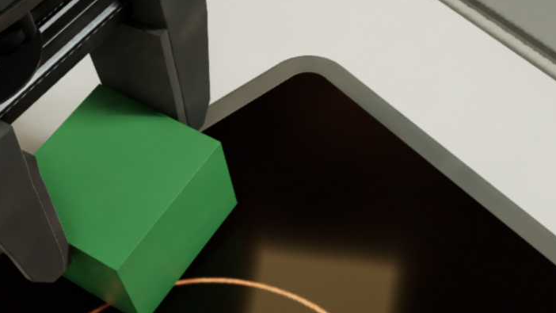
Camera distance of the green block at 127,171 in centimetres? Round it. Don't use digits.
twenty-two centimetres
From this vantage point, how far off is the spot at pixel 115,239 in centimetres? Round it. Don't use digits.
twenty-one centimetres
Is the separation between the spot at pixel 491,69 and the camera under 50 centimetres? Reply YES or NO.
YES
